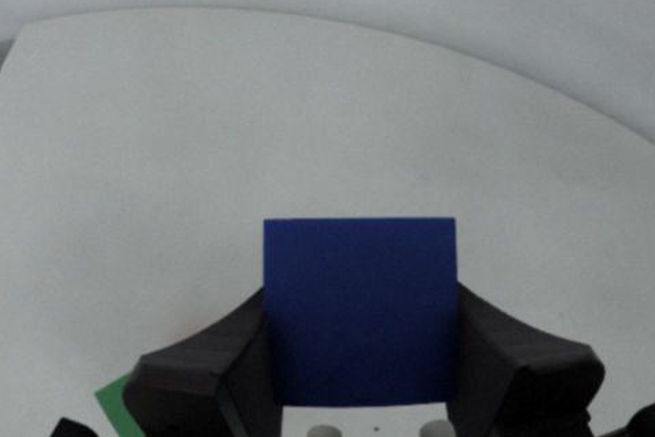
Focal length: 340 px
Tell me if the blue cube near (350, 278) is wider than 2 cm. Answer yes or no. Yes
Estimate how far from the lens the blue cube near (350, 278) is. Measured from the camera, the blue cube near (350, 278) is 8.4 cm away.
